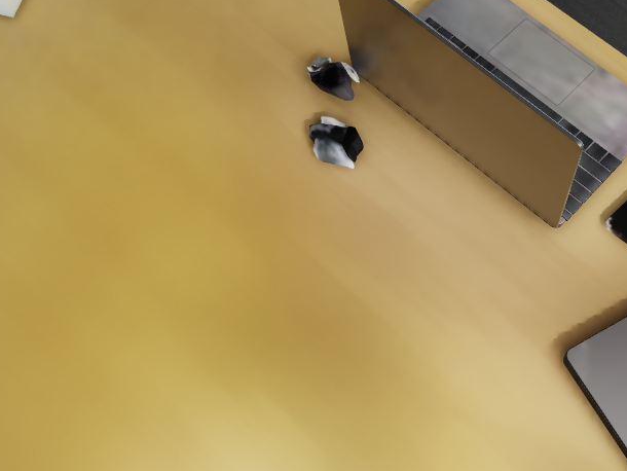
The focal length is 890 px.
Input: Distance, the open laptop @ (x=460, y=67) to the surface at (x=410, y=377)? Reply in plain English.
Output: The 3D distance between the open laptop @ (x=460, y=67) and the surface at (x=410, y=377) comes to 0.317 m.
Input: Would you say the open laptop @ (x=460, y=67) sits under 0.46 m away from the camera? True or false?
Output: False.
Input: Could you work out the distance between the surface at (x=153, y=396) and the surface at (x=626, y=376)? Reply in plain English.
Output: From the surface at (x=153, y=396) to the surface at (x=626, y=376) it is 0.477 m.
Input: Could you estimate how far the surface at (x=153, y=396) is from the camera? Reply in plain English.
Output: The camera sees the surface at (x=153, y=396) at a depth of 0.914 m.
Input: What's the straight distance from the surface at (x=624, y=159) over to the surface at (x=496, y=64)? Reply in plain English.
Output: The surface at (x=496, y=64) lies at a distance from the surface at (x=624, y=159) of about 0.192 m.
Input: I need to know which is nearer the camera, the surface at (x=496, y=64) or the surface at (x=147, y=383). Reply in plain English.
Output: Checking the surface at (x=496, y=64) against the surface at (x=147, y=383), the one with less depth is the surface at (x=147, y=383).
